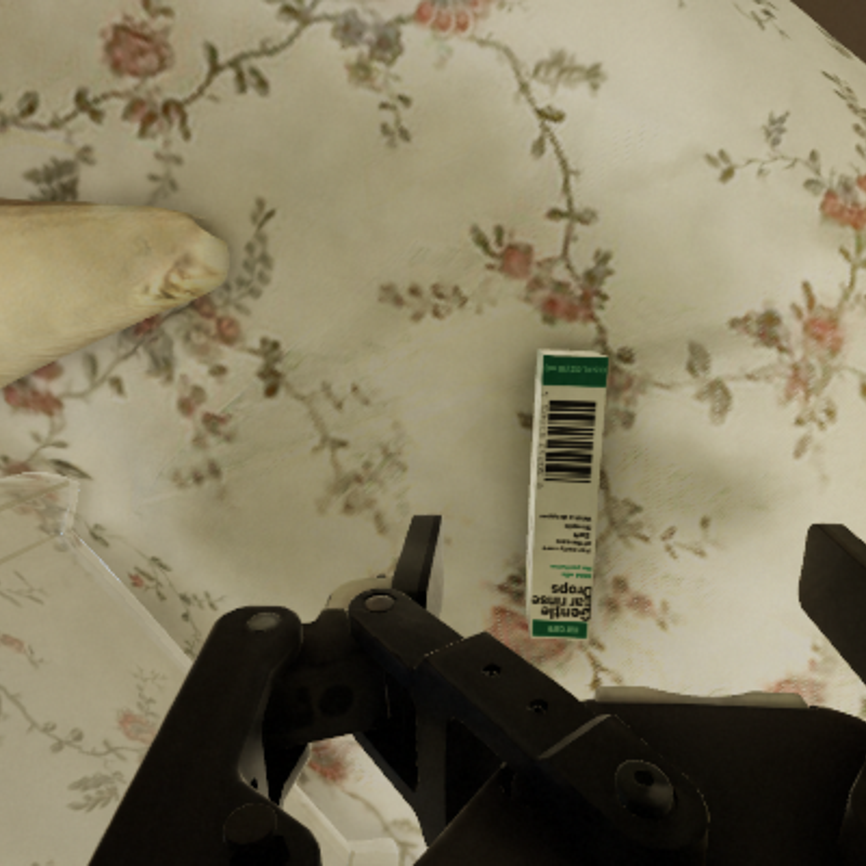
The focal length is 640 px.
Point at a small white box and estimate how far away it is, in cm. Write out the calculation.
Position in the image: (559, 568)
Edge pixels: (557, 638), (573, 350)
Size in pixels = sqrt((573 - 557)^2 + (638 - 350)^2) = 288 px
Physical size ≈ 10.3 cm
Distance = focal length * physical size / size in pixels = 640 * 10.3 / 288 = 22.9 cm
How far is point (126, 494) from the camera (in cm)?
27.9
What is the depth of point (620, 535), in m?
0.26
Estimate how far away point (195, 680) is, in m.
0.09
